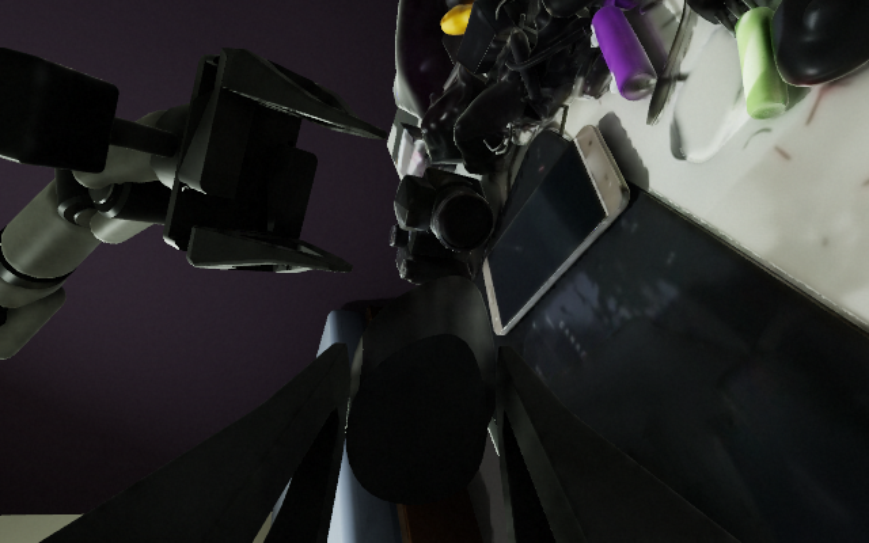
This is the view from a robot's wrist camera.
**Question:** Left/right offset of the purple battery seen at (634, 80) with respect to the end effector?
**Answer:** 11 cm to the right

**Question:** Looking at the image, how far left or right of the fingertips is the gold phone seen at (568, 189)?
**Answer:** 8 cm to the right

**Question:** Would a 12 cm advance of the TCP along its approach vector fall short of the gold phone seen at (568, 189)? Write 1 for yes and 0 for no.
**Answer:** 1

**Question:** Estimate depth: the purple battery seen at (634, 80).
**Answer:** 26 cm

